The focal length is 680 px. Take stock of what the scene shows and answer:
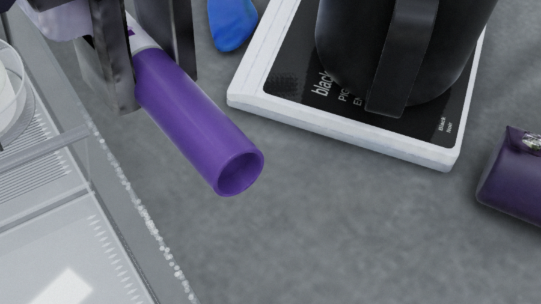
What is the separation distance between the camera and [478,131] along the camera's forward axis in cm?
36.5

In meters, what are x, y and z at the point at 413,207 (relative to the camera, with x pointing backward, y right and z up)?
(-0.338, 0.071, -0.027)

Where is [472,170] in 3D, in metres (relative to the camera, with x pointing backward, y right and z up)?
(-0.351, 0.103, -0.009)

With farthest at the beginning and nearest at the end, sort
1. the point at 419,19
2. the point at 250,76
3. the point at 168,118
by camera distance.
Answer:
the point at 250,76, the point at 419,19, the point at 168,118

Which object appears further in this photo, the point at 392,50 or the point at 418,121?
the point at 418,121

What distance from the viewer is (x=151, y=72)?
173 millimetres

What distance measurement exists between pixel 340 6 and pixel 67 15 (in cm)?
17.5

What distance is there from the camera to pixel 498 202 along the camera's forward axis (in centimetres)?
31.8

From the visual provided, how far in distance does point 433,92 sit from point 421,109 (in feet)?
0.054

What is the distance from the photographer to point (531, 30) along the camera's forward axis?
410 millimetres

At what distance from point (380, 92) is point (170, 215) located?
114 millimetres

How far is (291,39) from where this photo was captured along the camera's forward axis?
0.368m

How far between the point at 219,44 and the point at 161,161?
0.261ft

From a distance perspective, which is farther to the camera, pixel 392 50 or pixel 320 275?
pixel 320 275

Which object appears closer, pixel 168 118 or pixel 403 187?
pixel 168 118

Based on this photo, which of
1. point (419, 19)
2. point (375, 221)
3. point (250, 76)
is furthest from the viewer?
point (250, 76)

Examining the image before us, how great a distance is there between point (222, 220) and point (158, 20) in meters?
0.162

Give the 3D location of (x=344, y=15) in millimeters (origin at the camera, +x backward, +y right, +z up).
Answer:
(-307, 33, 61)

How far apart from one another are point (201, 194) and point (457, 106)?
13.9 centimetres

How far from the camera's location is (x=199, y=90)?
17.0cm

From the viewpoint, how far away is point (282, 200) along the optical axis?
327mm

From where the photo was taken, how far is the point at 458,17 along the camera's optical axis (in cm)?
28.7

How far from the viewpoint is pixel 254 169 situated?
0.164 m
